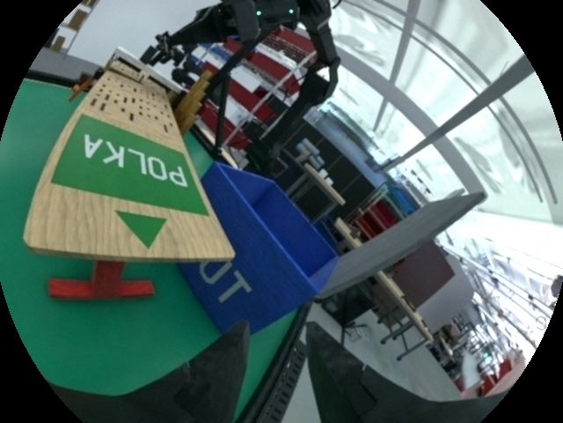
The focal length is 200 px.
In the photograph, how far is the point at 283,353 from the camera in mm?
233

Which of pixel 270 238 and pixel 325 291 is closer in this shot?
pixel 325 291

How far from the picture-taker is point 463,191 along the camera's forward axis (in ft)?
0.558

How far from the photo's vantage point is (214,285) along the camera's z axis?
21.1cm

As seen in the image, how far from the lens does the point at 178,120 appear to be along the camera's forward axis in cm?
22.7

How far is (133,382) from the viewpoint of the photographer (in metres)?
0.092

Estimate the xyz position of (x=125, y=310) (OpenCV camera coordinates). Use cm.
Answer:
(-15.7, 9.9, 14.0)

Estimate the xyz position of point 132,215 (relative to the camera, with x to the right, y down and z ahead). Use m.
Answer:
(-0.068, 0.002, 0.074)

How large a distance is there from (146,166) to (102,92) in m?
0.114

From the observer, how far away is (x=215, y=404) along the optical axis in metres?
0.032

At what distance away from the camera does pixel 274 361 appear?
0.737ft

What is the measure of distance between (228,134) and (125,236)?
190.1 cm

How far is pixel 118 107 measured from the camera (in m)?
0.116

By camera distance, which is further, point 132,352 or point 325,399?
point 132,352

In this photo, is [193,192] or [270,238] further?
[270,238]

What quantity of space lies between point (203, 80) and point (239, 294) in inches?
10.73

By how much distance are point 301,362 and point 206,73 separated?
1.604 ft
